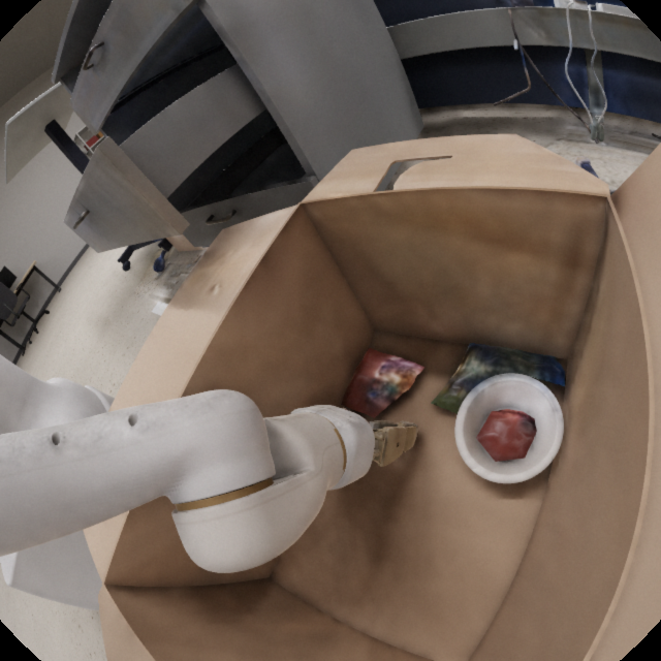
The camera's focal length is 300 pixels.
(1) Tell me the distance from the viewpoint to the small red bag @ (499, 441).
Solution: 31.9 cm
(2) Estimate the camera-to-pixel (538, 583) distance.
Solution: 15.0 cm
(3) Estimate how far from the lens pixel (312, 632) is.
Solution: 22.7 cm
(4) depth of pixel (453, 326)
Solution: 41.0 cm
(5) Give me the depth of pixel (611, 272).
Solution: 16.0 cm
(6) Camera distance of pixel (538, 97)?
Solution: 58.2 cm
